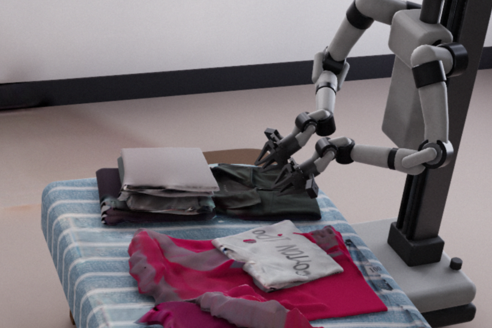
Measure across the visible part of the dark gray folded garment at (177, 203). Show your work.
Actual size ≈ 26.2 cm
Endpoints: (126, 203), (214, 204)
Apparent size = √((214 - 126)² + (204 - 203)²) = 88 px
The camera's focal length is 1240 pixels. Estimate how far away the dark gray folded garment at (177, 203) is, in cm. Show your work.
Depth = focal length × actual size / apparent size = 1240 × 26.2 / 88 = 369.2 cm
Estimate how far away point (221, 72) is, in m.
5.382
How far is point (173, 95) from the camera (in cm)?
534.9
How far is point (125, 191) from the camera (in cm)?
366.2
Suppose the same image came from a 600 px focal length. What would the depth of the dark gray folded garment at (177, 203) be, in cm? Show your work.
Depth = focal length × actual size / apparent size = 600 × 26.2 / 88 = 178.6 cm
